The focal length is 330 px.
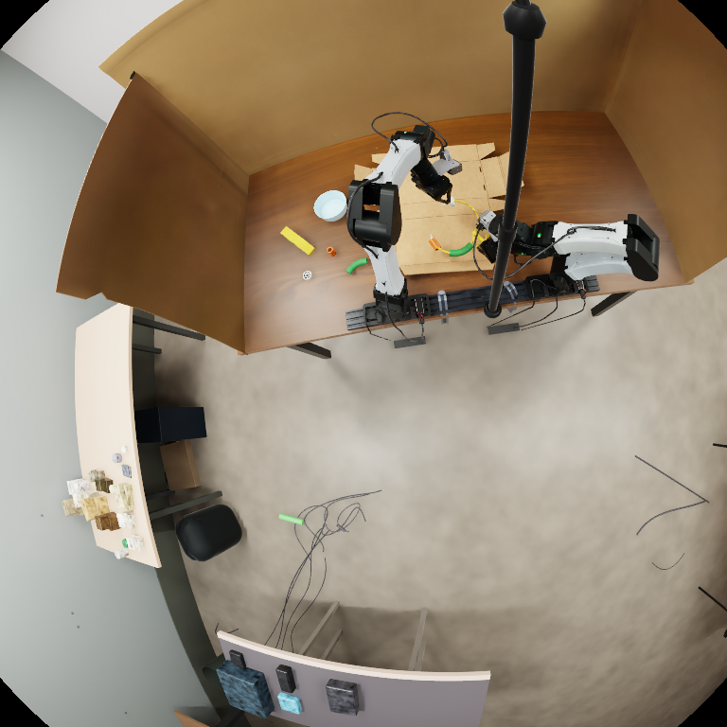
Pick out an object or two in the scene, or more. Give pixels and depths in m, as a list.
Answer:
- light blue bowl [325, 207]: 1.110 m

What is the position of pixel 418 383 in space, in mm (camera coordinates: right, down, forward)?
(290, 107, 1719)

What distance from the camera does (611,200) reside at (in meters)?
0.838

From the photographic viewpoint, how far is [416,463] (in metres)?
1.674

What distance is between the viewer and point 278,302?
1117mm

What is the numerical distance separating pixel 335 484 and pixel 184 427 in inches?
39.87

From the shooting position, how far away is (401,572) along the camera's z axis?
1.617 meters

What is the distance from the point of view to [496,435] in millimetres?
1581

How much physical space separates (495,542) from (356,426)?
1014mm

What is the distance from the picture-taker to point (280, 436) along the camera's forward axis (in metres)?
1.896

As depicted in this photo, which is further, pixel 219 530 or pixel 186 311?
pixel 219 530

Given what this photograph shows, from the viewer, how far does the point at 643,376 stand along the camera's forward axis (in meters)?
1.377

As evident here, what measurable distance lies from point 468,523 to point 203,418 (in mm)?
1776

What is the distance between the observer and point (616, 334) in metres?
1.447

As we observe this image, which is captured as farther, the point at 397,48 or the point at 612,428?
the point at 612,428

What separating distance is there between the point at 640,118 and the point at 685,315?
129.3cm

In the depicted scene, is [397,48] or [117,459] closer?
[397,48]

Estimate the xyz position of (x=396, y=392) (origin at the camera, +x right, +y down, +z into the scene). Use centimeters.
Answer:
(17.3, 15.3, 174.5)
